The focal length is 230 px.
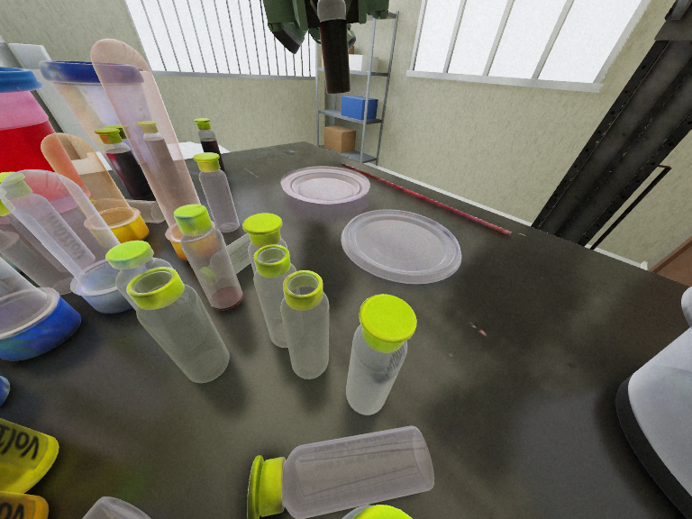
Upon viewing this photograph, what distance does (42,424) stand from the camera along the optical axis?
8.9cm

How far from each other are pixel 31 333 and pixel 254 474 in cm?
12.3

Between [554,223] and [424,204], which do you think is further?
[554,223]

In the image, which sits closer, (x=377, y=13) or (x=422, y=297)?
(x=422, y=297)

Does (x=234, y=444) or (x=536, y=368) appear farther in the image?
(x=536, y=368)

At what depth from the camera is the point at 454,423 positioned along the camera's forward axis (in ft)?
0.32

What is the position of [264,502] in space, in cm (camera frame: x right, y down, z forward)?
(-2.4, 7.2, 6.7)

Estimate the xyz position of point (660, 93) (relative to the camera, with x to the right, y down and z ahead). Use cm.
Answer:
(67.3, -35.6, 49.0)

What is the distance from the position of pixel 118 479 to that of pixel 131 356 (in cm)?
5.1

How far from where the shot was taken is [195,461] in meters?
0.08

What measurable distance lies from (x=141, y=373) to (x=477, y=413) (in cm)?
15.3

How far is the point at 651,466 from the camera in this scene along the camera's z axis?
87 mm

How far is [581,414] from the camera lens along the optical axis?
0.338 feet

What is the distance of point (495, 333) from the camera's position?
0.13 metres

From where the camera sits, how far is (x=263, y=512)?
67mm

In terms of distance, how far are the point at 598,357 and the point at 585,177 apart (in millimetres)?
765

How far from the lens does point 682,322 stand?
14.7 cm
